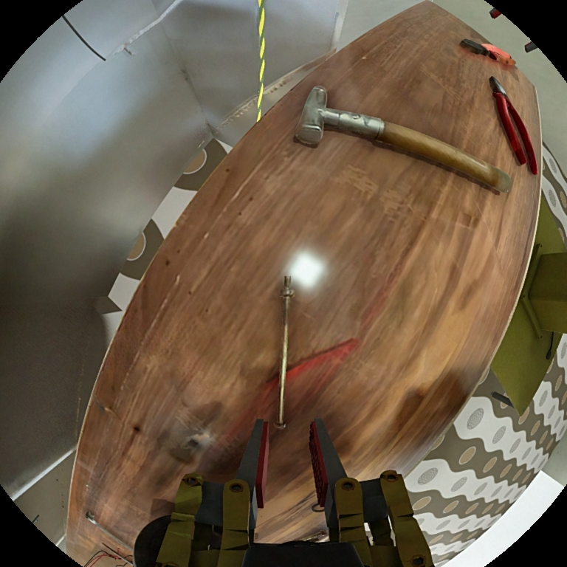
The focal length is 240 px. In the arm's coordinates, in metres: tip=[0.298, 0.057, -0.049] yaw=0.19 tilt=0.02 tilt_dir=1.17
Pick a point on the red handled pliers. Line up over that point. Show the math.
Red handled pliers: pixel (518, 151)
Where the gripper would land: (287, 409)
Offset right in the picture ≈ 0.292 m
Offset up in the picture ≈ 0.264 m
Picture right, in the arm's axes = (cos(yaw), sin(yaw)) = (cos(0.19), sin(0.19)) = (0.982, 0.189)
Picture up, in the arm's axes = (-sin(yaw), cos(yaw)) = (-0.189, 0.982)
Move = offset right × picture right + offset up × picture up = 0.292 × (0.982, 0.189) + 0.264 × (-0.189, 0.982) = (0.237, 0.314) m
New position = tip + move = (0.298, 0.057) + (0.237, 0.314) = (0.535, 0.371) m
Length of the move = √(0.237² + 0.314²) = 0.393 m
Lined up before moving (within 0.02 m)? 0.393 ≥ 0.02, so no
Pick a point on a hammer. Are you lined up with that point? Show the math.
Hammer: pixel (309, 135)
Where the gripper would land: (287, 409)
Offset right in the picture ≈ 0.017 m
Offset up in the picture ≈ 0.210 m
Picture right, in the arm's axes = (cos(yaw), sin(yaw)) = (cos(0.19), sin(0.19)) = (0.982, 0.189)
Picture up, in the arm's axes = (-sin(yaw), cos(yaw)) = (-0.189, 0.982)
Move = offset right × picture right + offset up × picture up = 0.017 × (0.982, 0.189) + 0.210 × (-0.189, 0.982) = (-0.023, 0.209) m
New position = tip + move = (0.298, 0.057) + (-0.023, 0.209) = (0.275, 0.266) m
Length of the move = √((-0.023)² + 0.209²) = 0.210 m
Lined up (within 0.02 m)? 0.210 ≥ 0.02, so no
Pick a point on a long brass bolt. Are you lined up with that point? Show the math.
Long brass bolt: pixel (289, 292)
Where the gripper would land: (287, 409)
Offset right in the picture ≈ 0.000 m
Offset up in the picture ≈ 0.093 m
Picture right, in the arm's axes = (cos(yaw), sin(yaw)) = (cos(0.19), sin(0.19)) = (0.982, 0.189)
Picture up, in the arm's axes = (-sin(yaw), cos(yaw)) = (-0.189, 0.982)
Move = offset right × picture right + offset up × picture up = 0.000 × (0.982, 0.189) + 0.093 × (-0.189, 0.982) = (-0.018, 0.091) m
New position = tip + move = (0.298, 0.057) + (-0.018, 0.091) = (0.280, 0.148) m
Length of the move = √((-0.018)² + 0.091²) = 0.093 m
Lined up (within 0.02 m)? 0.093 ≥ 0.02, so no
